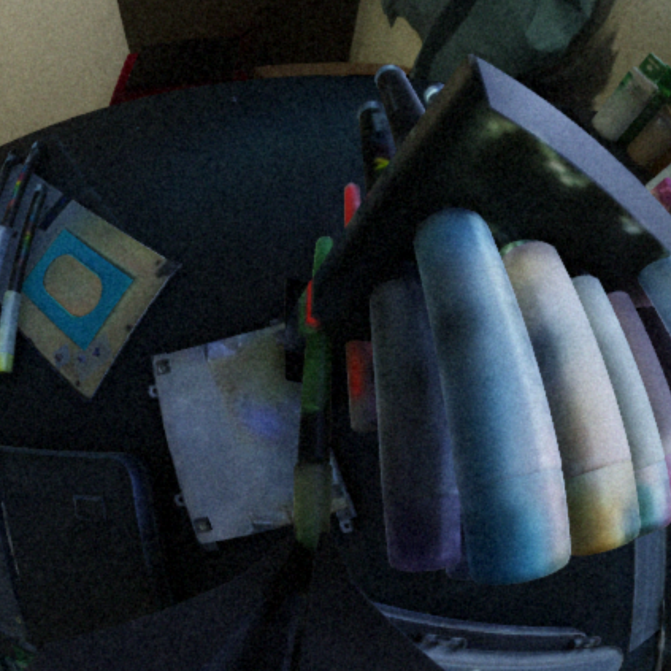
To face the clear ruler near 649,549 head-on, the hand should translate twenty-three centimetres to the right and eleven centimetres down.
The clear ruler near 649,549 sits fifteen centimetres from the camera.
